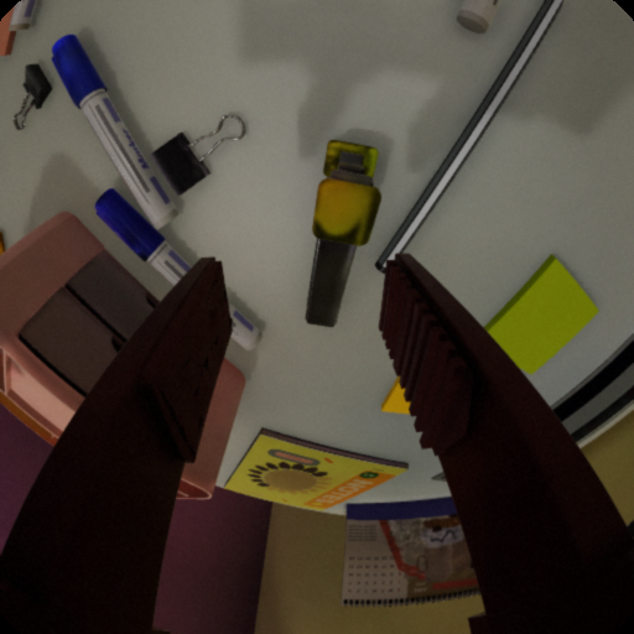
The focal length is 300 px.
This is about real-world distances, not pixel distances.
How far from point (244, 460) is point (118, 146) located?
1.064ft

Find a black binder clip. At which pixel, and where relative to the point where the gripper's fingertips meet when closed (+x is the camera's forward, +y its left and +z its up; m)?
(176, 167), offset (0.040, 0.063, 0.064)

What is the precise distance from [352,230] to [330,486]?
0.352 metres

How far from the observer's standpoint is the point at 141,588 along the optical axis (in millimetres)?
22

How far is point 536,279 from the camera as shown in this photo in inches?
5.54

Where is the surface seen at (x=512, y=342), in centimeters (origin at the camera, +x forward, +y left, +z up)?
(17.1, -13.1, -1.7)

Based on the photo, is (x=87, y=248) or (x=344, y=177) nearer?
(x=344, y=177)

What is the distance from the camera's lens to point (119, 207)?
0.124 metres

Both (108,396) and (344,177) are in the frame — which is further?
(344,177)

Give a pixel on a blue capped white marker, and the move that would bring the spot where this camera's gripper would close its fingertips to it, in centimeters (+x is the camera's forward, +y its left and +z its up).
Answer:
(99, 99), offset (1.0, 9.9, 9.6)

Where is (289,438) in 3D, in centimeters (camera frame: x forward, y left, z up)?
(27.4, 2.7, -11.9)

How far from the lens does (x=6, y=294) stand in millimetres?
91

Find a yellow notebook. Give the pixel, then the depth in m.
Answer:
[318,472], 0.318 m

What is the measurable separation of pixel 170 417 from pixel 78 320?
0.138 meters

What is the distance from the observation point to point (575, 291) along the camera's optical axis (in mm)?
140

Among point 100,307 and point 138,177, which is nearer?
point 138,177

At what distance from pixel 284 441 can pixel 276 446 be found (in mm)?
15

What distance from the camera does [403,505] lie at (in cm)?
41.0

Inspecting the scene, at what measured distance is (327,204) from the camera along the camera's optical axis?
0.096 meters

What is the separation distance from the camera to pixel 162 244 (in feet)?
0.465
